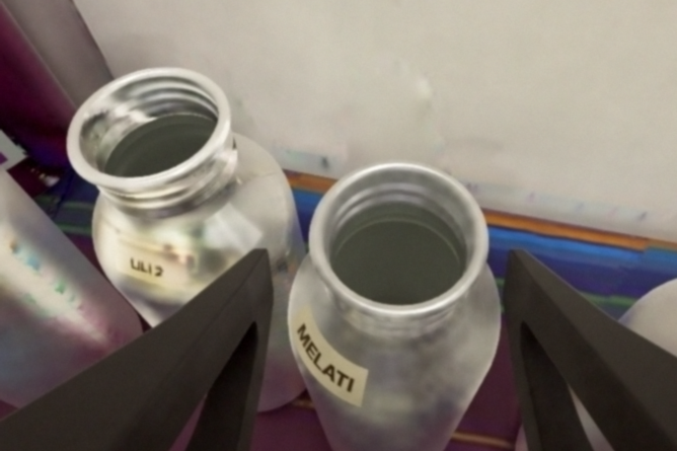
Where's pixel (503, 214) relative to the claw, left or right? Right.
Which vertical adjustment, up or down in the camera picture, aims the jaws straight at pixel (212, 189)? Up.
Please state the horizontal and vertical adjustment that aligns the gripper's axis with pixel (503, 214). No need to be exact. Right: 6 cm, down: 9 cm.
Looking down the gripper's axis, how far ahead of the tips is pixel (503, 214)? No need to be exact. About 14 cm.
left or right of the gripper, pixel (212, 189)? Left.
